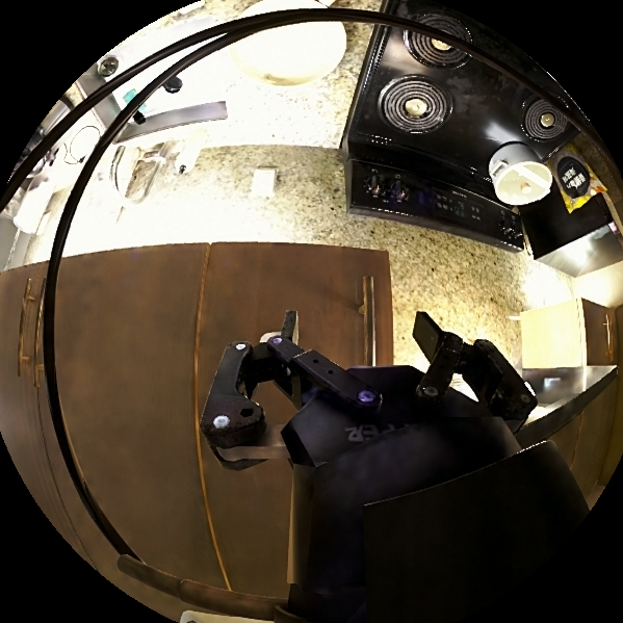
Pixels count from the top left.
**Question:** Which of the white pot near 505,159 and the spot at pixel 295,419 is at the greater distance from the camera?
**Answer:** the white pot near 505,159

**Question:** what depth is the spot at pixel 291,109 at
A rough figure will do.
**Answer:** Around 54 cm.

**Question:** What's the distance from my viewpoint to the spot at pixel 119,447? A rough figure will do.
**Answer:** Approximately 22 cm.

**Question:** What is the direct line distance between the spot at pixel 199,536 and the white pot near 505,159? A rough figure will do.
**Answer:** Roughly 119 cm.

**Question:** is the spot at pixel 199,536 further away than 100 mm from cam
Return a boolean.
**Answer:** True

